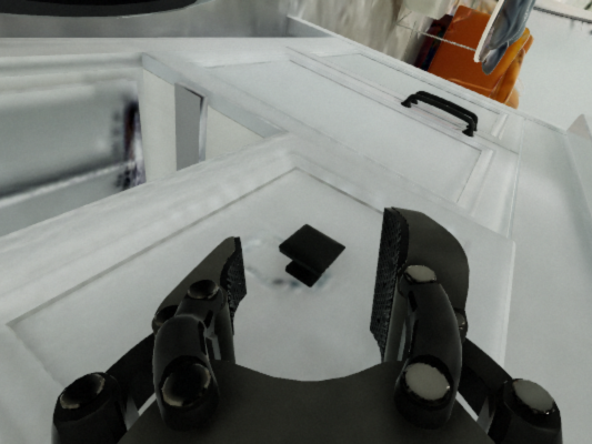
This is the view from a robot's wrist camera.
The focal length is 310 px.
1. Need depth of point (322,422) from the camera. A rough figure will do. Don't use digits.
Five centimetres.
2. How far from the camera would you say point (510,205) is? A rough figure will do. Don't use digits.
Thirty-one centimetres.
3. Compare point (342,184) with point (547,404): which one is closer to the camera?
Point (547,404).
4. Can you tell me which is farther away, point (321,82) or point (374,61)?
Point (374,61).
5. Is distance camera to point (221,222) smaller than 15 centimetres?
No.
